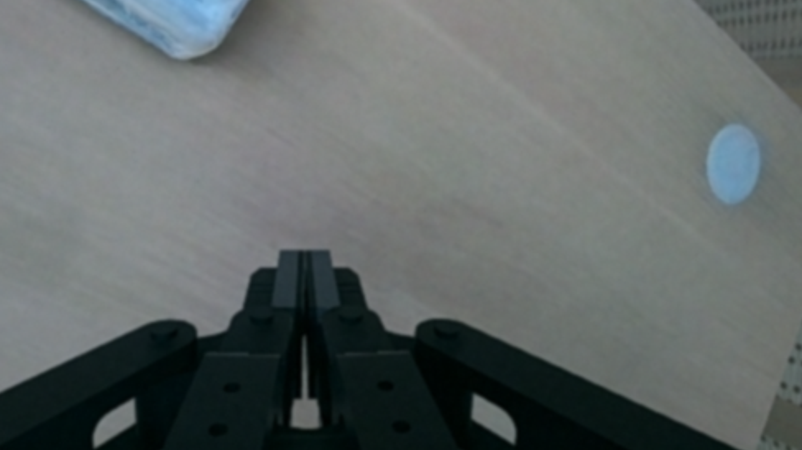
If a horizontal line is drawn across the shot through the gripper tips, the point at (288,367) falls below it.
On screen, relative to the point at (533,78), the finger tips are lower.
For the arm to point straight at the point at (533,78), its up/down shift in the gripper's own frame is 1.5in up.
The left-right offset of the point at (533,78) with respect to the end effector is 7.1in right.
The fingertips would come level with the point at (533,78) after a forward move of 11.8in.
